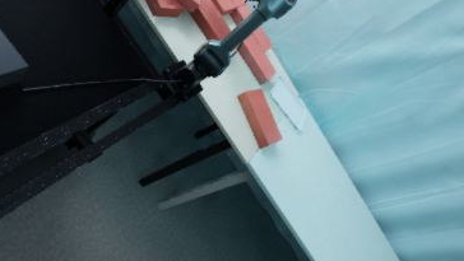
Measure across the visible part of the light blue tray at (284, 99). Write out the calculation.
Physical size: about 26.2 cm
Edge pixels: (274, 83), (304, 123)
Size in pixels = sqrt((304 - 274)^2 + (123 - 83)^2) = 50 px
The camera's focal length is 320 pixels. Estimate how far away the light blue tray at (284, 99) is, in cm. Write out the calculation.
Depth = focal length * physical size / size in pixels = 320 * 26.2 / 50 = 167.7 cm
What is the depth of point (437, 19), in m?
1.336
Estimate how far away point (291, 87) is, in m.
1.693
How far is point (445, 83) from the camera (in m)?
1.434
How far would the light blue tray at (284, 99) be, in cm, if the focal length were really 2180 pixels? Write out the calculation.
Depth = focal length * physical size / size in pixels = 2180 * 26.2 / 50 = 1142.3 cm
